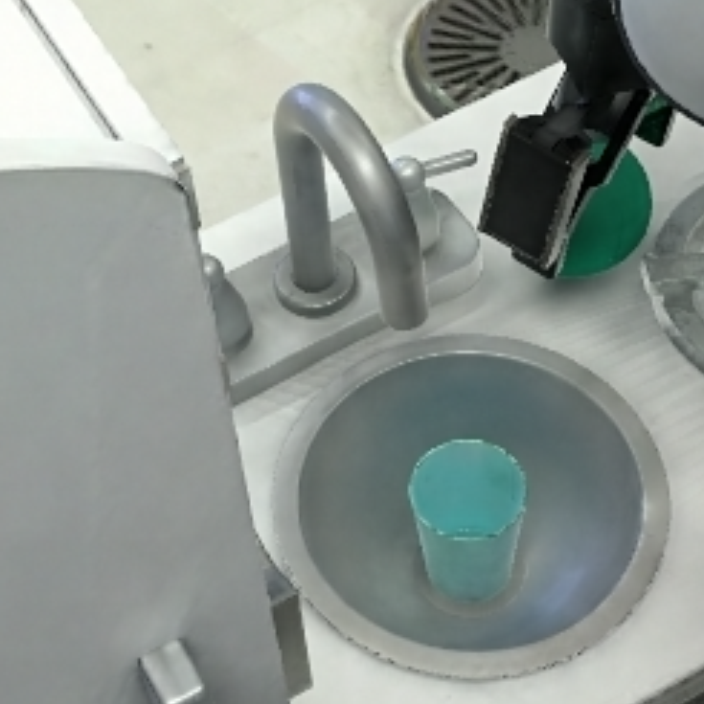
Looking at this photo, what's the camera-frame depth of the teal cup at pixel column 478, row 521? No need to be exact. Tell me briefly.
About 78cm.
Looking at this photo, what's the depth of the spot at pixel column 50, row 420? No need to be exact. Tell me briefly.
About 36cm.
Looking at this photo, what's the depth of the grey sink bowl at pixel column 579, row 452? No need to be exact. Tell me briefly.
About 77cm.
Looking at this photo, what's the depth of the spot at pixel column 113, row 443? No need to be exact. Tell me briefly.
About 37cm.
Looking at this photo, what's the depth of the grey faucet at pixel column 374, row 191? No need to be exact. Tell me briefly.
About 63cm.
